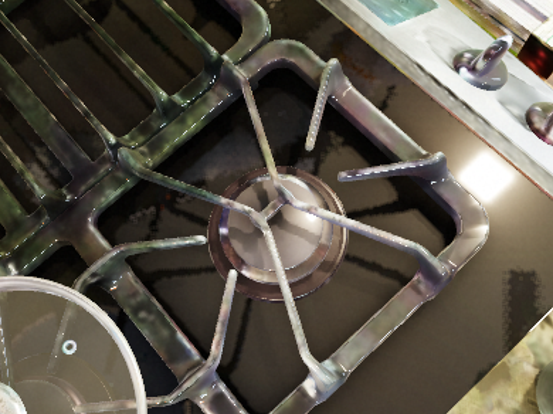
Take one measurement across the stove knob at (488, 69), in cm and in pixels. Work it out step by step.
Real size ≈ 3.6 cm
Edges: (481, 49), (496, 90)
Apparent size = √((496 − 481)² + (90 − 49)²) = 44 px
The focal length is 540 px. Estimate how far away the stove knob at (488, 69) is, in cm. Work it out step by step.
Depth = focal length × real size / apparent size = 540 × 3.6 / 44 = 44.2 cm
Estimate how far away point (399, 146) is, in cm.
39.6
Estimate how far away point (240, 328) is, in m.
0.400
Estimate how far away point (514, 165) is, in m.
0.410
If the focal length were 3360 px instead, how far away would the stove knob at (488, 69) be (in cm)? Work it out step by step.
Depth = focal length × real size / apparent size = 3360 × 3.6 / 44 = 274.9 cm
